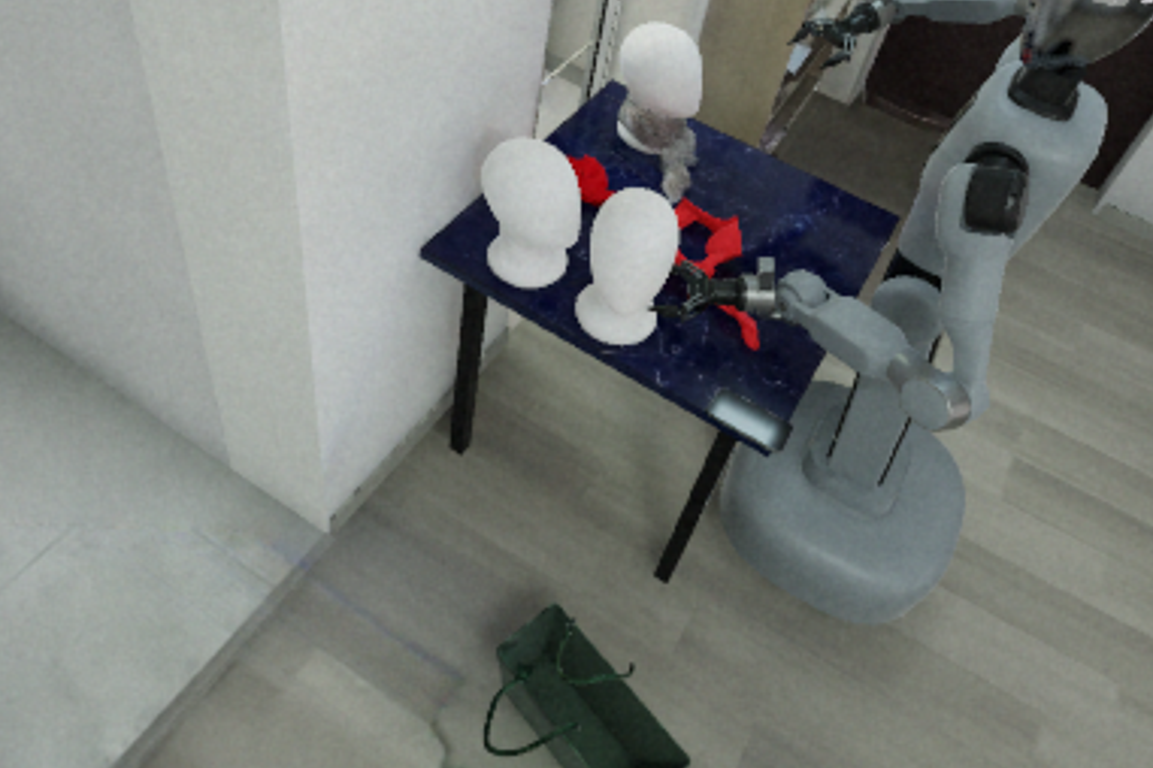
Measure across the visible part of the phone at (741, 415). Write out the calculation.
Real size ≈ 15.6 cm
Edge pixels: (712, 399), (787, 441)
Apparent size = √((787 - 712)² + (441 - 399)²) = 86 px
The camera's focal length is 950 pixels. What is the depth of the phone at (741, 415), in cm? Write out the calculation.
Depth = focal length × real size / apparent size = 950 × 15.6 / 86 = 172.3 cm
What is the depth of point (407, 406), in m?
2.362
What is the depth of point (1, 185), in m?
2.105
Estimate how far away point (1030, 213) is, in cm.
158.0
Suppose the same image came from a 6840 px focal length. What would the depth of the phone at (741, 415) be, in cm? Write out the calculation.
Depth = focal length × real size / apparent size = 6840 × 15.6 / 86 = 1240.7 cm
